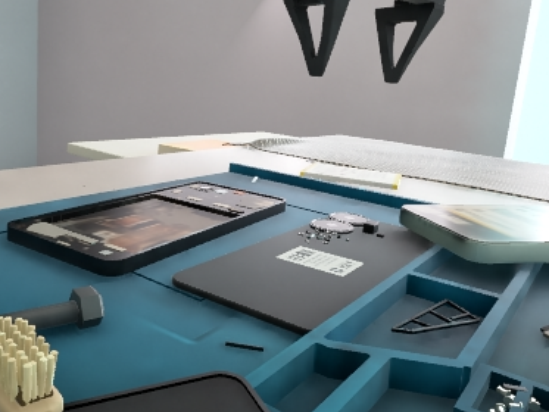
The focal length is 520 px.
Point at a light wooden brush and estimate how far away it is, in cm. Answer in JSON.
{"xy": [22, 380], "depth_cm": 10.6}
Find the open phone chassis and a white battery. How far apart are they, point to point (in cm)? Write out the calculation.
Open phone chassis: pixel (103, 249), depth ≈ 23.0 cm
White battery: pixel (355, 178), depth ≈ 47.5 cm
Difference across the image ≈ 17.5 cm
Depth difference = 47.5 - 23.0 = 24.5 cm
Total distance = √(difference across the image² + depth difference²) = √(17.5² + 24.5²) = 30.1 cm
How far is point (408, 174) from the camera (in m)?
0.54
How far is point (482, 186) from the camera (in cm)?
49.6
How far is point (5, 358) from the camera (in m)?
0.11
